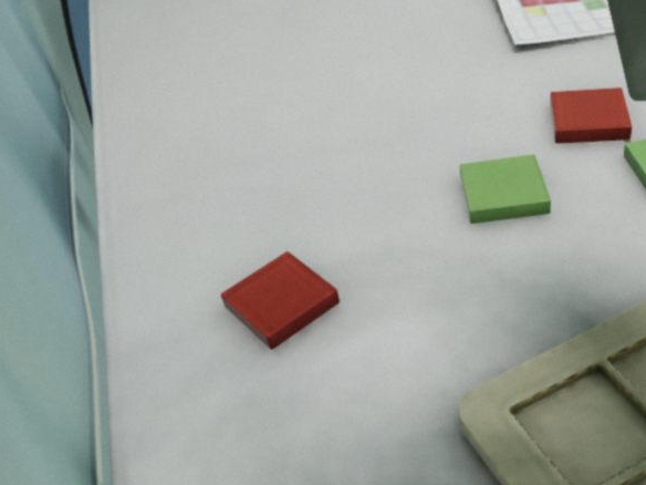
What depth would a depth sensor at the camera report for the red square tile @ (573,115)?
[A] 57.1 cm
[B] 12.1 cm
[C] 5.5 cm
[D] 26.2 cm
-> D
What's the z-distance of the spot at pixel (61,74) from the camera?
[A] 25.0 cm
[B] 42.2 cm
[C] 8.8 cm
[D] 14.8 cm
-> B
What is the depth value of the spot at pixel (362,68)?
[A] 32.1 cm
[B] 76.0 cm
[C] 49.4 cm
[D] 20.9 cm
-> A
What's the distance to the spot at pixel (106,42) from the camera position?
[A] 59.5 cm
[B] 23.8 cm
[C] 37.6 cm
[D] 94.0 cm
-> C
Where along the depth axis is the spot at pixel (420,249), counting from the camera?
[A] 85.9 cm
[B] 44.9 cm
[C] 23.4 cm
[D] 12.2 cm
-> C
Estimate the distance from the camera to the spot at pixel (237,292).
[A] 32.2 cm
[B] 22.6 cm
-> B
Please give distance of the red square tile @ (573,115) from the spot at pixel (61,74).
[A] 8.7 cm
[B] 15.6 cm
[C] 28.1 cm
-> C
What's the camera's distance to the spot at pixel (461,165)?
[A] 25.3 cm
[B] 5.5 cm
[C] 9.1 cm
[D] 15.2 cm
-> A
